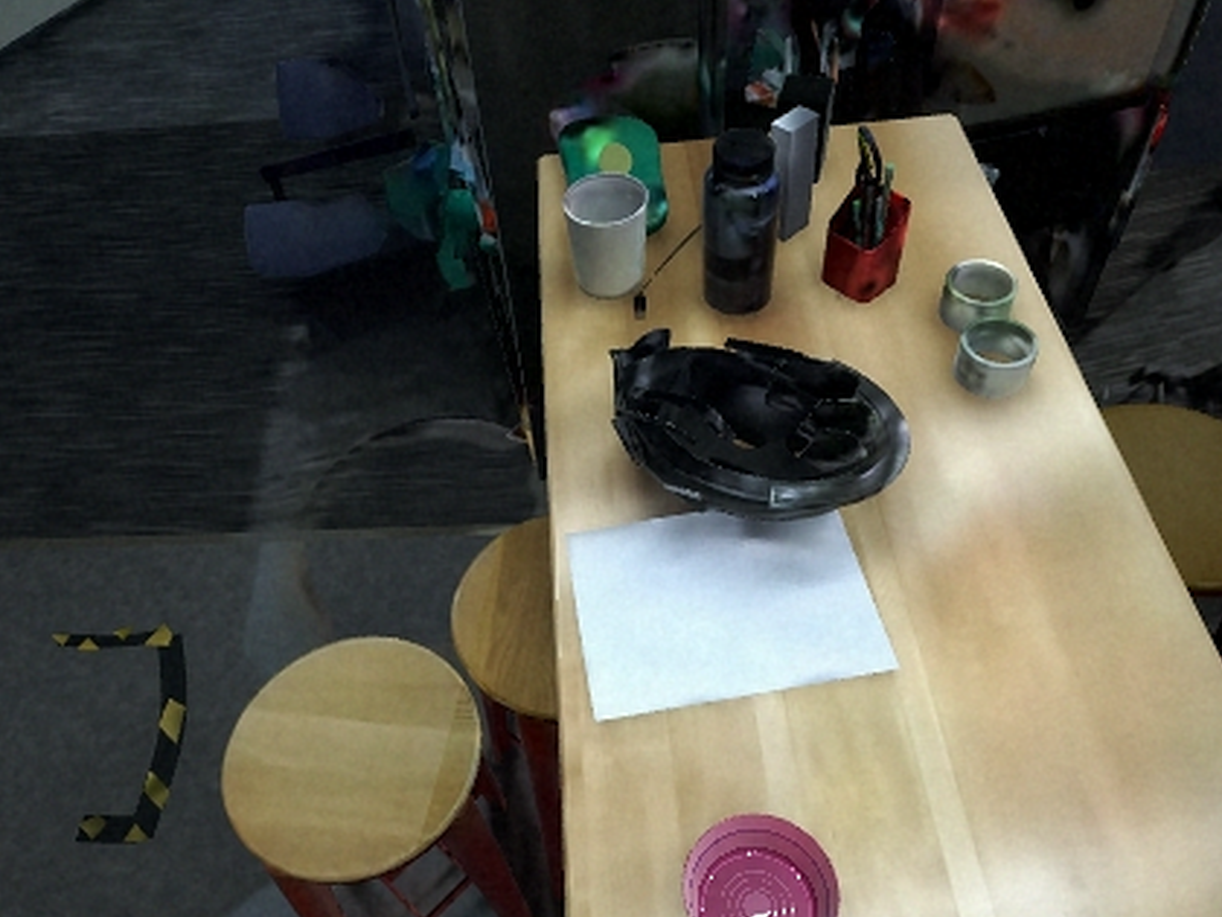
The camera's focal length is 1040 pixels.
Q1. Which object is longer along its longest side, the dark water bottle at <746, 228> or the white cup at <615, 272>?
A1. The dark water bottle, at its longest.

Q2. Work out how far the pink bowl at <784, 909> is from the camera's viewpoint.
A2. 83.0 cm or so.

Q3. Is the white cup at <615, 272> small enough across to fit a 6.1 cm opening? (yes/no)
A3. No

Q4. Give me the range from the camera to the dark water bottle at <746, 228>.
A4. Its depth is about 115.9 cm.

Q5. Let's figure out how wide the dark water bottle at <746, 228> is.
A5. Looks like 8.6 cm.

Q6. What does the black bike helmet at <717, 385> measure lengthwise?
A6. My estimate is 27.7 cm.

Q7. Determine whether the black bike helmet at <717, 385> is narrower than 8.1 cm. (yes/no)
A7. No

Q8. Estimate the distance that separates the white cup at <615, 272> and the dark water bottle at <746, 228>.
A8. Approximately 17.8 cm.

